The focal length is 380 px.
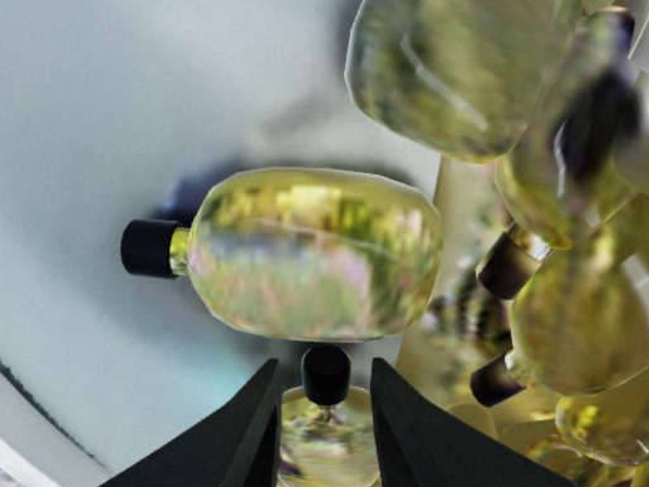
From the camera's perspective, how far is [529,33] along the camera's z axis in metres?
0.057

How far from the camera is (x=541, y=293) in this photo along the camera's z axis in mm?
82

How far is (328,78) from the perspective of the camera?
0.278ft

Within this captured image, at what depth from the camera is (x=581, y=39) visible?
0.189ft

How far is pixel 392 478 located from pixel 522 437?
57mm

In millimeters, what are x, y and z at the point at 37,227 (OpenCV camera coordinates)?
(-97, -4, 102)

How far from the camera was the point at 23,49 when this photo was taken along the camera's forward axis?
2.98 inches

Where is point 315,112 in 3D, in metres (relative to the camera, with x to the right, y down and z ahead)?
(-0.002, -0.032, 0.089)

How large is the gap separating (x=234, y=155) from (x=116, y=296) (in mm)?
66

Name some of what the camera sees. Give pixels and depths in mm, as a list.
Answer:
- perfume bottle [273,254]: 79 mm

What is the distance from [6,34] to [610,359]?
7.59 inches

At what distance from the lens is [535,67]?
0.199ft

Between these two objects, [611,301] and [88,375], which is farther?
[88,375]

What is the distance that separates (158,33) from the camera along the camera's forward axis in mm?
78

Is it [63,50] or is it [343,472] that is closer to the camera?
[63,50]

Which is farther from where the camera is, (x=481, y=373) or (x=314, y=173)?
(x=481, y=373)

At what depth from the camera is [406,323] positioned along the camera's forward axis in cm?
9.2

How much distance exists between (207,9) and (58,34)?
0.151ft
